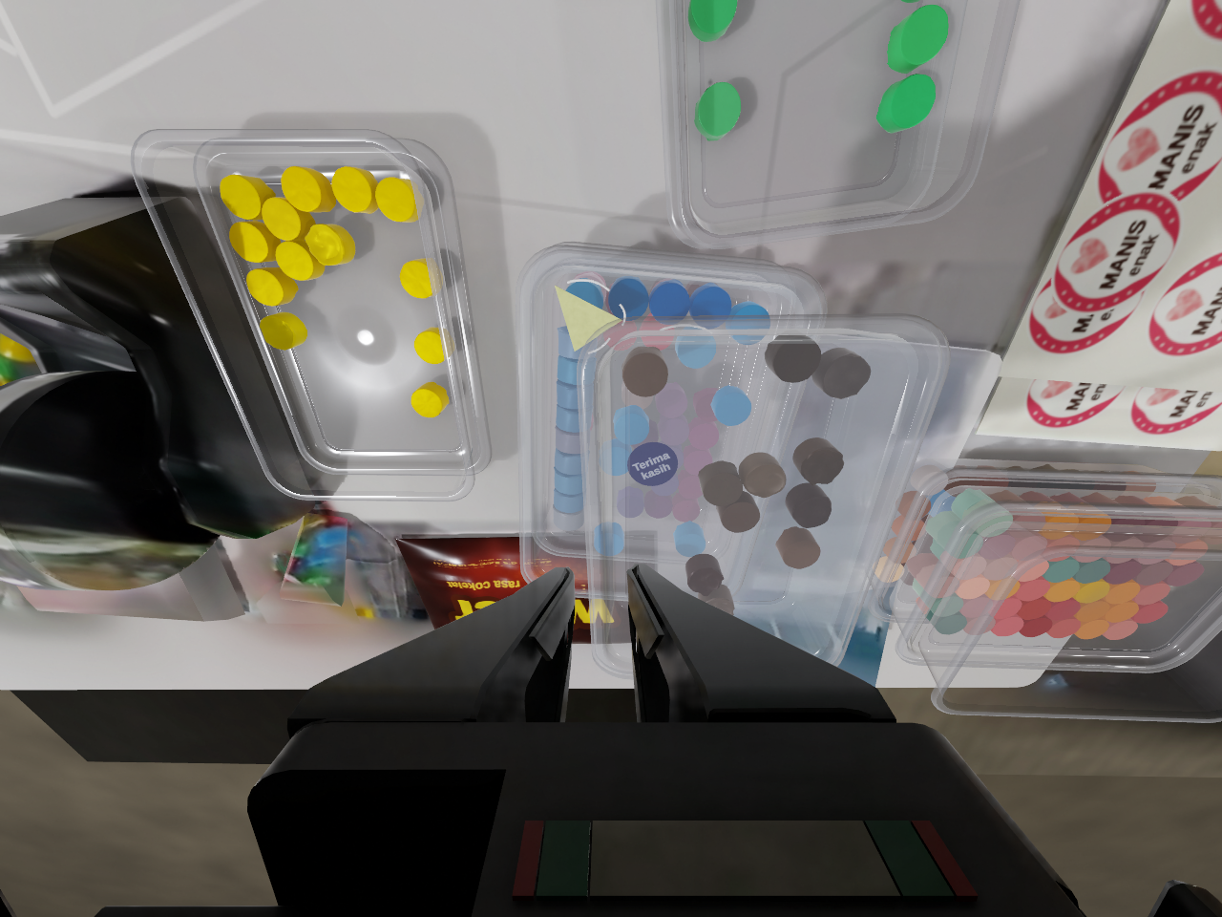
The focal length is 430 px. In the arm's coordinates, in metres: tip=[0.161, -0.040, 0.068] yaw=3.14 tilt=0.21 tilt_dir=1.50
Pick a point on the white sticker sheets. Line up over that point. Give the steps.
White sticker sheets: at (1029, 403)
Where the gripper would land: (607, 495)
Error right in the image ≈ 0.243 m
Error up in the image ≈ 0.000 m
Image right, in the arm's axes = (cos(yaw), sin(yaw)) = (cos(3.14), sin(3.14)) = (-1.000, 0.002)
Image up, in the arm's axes = (-sin(yaw), cos(yaw)) = (-0.002, -1.000)
Move = error right · image right + error up · image up = 0.243 · (-1.000, 0.002) + 0.000 · (-0.002, -1.000) = (-0.243, 0.000) m
Goal = tip + move = (0.161, -0.040) + (-0.243, 0.000) = (-0.082, -0.040) m
Length of the move = √((-0.243)² + 0.000²) = 0.243 m
Already lined up (within 0.02 m)? 0.243 ≥ 0.02, so no
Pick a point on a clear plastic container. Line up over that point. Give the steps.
Clear plastic container: at (1071, 582)
Where the gripper would land: (607, 495)
Error right in the image ≈ 0.247 m
Error up in the image ≈ -0.076 m
Image right, in the arm's axes = (cos(yaw), sin(yaw)) = (cos(3.14), sin(3.14)) = (-1.000, 0.002)
Image up, in the arm's axes = (-sin(yaw), cos(yaw)) = (-0.002, -1.000)
Move = error right · image right + error up · image up = 0.247 · (-1.000, 0.002) + (-0.076) · (-0.002, -1.000) = (-0.247, 0.076) m
Goal = tip + move = (0.161, -0.040) + (-0.247, 0.076) = (-0.086, 0.036) m
Length of the move = √((-0.247)² + 0.076²) = 0.258 m
Already lined up (within 0.02 m)? 0.258 ≥ 0.02, so no
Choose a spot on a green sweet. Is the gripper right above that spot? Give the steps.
Green sweet: at (721, 117)
Where the gripper would land: (607, 495)
Error right in the image ≈ 0.046 m
Error up in the image ≈ 0.131 m
Image right, in the arm's axes = (cos(yaw), sin(yaw)) = (cos(3.14), sin(3.14)) = (-1.000, 0.002)
Image up, in the arm's axes = (-sin(yaw), cos(yaw)) = (-0.002, -1.000)
Move = error right · image right + error up · image up = 0.046 · (-1.000, 0.002) + 0.131 · (-0.002, -1.000) = (-0.046, -0.131) m
Goal = tip + move = (0.161, -0.040) + (-0.046, -0.131) = (0.115, -0.171) m
Length of the move = √((-0.046)² + (-0.131)²) = 0.139 m
Lined up (within 0.02 m)? 0.139 ≥ 0.02, so no
